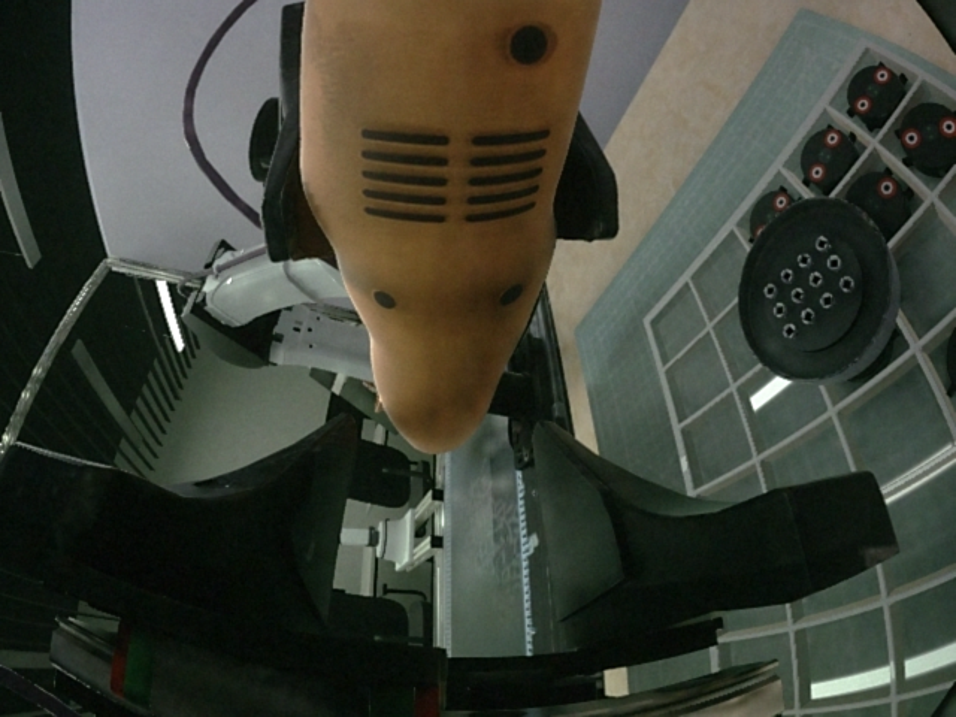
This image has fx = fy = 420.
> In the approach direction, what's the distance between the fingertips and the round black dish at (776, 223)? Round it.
12 cm
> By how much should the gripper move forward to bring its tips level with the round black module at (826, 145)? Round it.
14 cm
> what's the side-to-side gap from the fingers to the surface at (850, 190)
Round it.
right 24 cm
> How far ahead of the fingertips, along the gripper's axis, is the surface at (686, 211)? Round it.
25 cm
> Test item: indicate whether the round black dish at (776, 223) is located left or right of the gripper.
right
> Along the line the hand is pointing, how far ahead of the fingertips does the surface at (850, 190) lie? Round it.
10 cm
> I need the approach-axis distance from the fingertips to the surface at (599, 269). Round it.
33 cm
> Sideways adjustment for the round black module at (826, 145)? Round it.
right 24 cm
